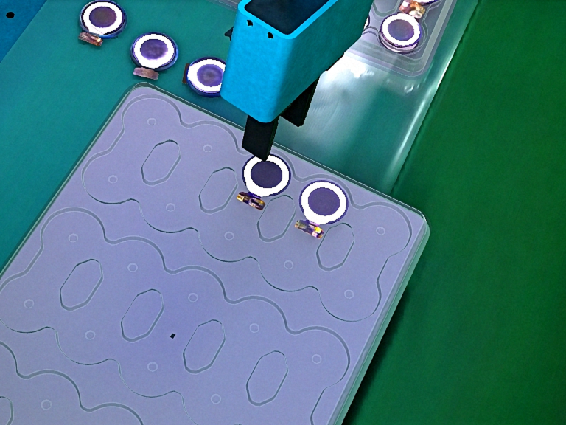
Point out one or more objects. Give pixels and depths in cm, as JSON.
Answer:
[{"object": "white rimmed disc", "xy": [153, 48], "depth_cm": 107.3}]

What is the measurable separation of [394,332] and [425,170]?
0.18 metres

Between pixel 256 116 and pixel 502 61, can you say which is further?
pixel 502 61

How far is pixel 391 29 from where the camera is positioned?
3.605 ft

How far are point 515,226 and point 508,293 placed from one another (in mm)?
75

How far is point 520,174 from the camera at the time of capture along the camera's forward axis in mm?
1073

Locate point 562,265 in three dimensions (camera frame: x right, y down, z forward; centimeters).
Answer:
(27.4, 5.2, 102.8)

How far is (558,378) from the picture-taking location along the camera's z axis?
970mm

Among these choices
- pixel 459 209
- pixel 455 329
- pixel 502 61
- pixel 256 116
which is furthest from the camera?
pixel 502 61

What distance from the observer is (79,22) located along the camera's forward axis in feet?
3.55

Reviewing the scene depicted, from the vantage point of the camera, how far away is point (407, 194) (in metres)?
1.05

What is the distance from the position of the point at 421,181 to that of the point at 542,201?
4.91 inches

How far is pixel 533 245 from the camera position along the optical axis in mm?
1035

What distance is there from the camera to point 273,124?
2.661 ft

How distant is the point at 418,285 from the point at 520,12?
36.9 cm

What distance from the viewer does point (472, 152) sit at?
42.50 inches

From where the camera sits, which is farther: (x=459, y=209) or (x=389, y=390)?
(x=459, y=209)

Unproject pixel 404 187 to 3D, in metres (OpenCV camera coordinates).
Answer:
(0.122, -0.025, 1.051)
